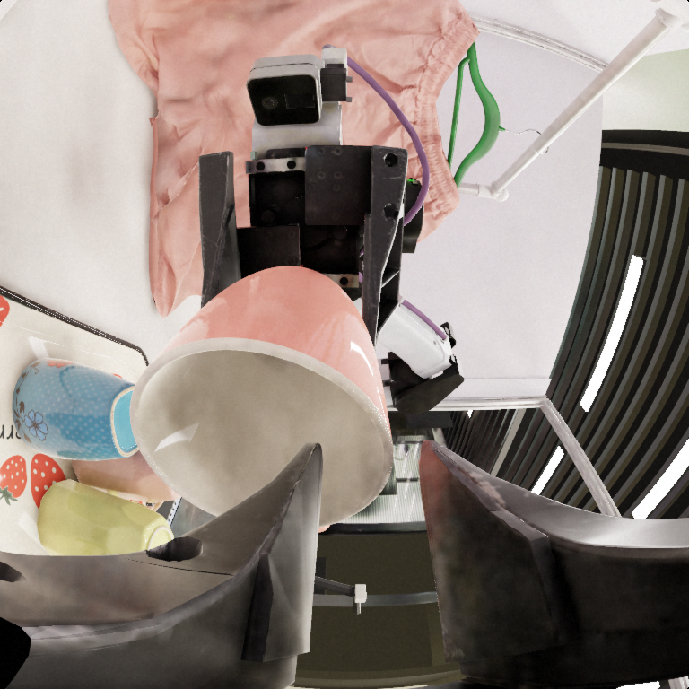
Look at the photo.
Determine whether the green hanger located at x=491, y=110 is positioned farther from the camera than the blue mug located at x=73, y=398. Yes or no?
yes

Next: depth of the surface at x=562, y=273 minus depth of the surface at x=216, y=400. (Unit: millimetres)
622

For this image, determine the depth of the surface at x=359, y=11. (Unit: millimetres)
257

